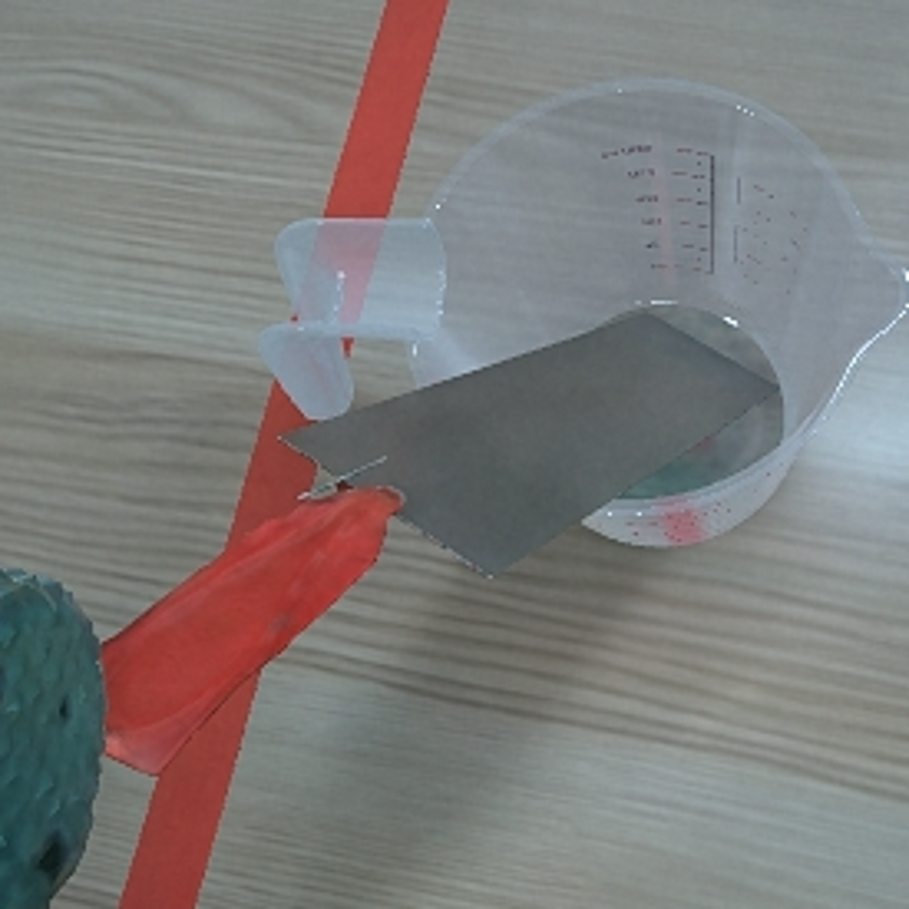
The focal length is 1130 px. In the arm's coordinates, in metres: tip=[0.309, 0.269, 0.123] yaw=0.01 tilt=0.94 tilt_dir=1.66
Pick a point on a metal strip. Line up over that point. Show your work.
Metal strip: at (530, 467)
Spot straight below the gripper: (740, 714)
Error right in the picture ≈ -0.037 m
Error up in the picture ≈ 0.039 m
Picture right, in the arm's axes = (cos(yaw), sin(yaw)) = (cos(0.01), sin(0.01)) = (1.000, 0.010)
Picture up, in the arm's axes = (-sin(yaw), cos(yaw)) = (-0.010, 1.000)
Move = error right × picture right + error up × picture up = -0.037 × (1.000, 0.010) + 0.039 × (-0.010, 1.000) = (-0.037, 0.039) m
New position = tip + move = (0.309, 0.269) + (-0.037, 0.039) = (0.272, 0.308) m
Length of the move = √((-0.037)² + 0.039²) = 0.054 m
Lined up before the move (within 0.02 m)? 0.054 ≥ 0.02, so no
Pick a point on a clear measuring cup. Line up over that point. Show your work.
Clear measuring cup: at (623, 199)
Spot straight below the gripper: (740, 714)
Error right in the picture ≈ -0.024 m
Error up in the picture ≈ 0.119 m
Picture right, in the arm's axes = (cos(yaw), sin(yaw)) = (cos(0.01), sin(0.01)) = (1.000, 0.010)
Picture up, in the arm's axes = (-sin(yaw), cos(yaw)) = (-0.010, 1.000)
Move = error right × picture right + error up × picture up = -0.024 × (1.000, 0.010) + 0.119 × (-0.010, 1.000) = (-0.025, 0.119) m
New position = tip + move = (0.309, 0.269) + (-0.025, 0.119) = (0.284, 0.388) m
Length of the move = √((-0.025)² + 0.119²) = 0.122 m
Lined up before the move (within 0.02 m)? 0.122 ≥ 0.02, so no
